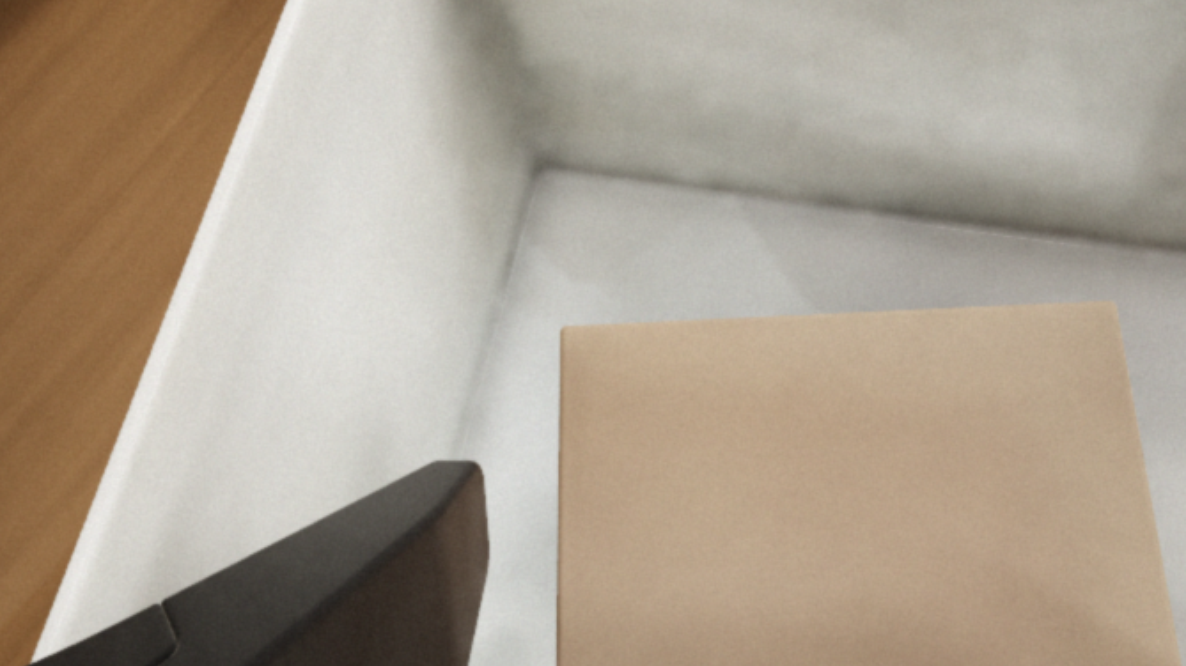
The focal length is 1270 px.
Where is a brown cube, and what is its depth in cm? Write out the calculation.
Pixel: (874, 525)
Edge pixels: (556, 629), (1171, 609)
Size in the image = sqrt((1171 - 556)^2 + (629 - 609)^2) = 615 px
Actual size ≈ 5.8 cm
Depth = focal length * actual size / size in the image = 1270 * 5.8 / 615 = 12.0 cm
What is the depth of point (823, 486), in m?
0.126
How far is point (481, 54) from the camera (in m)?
0.174
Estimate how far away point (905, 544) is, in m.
0.124
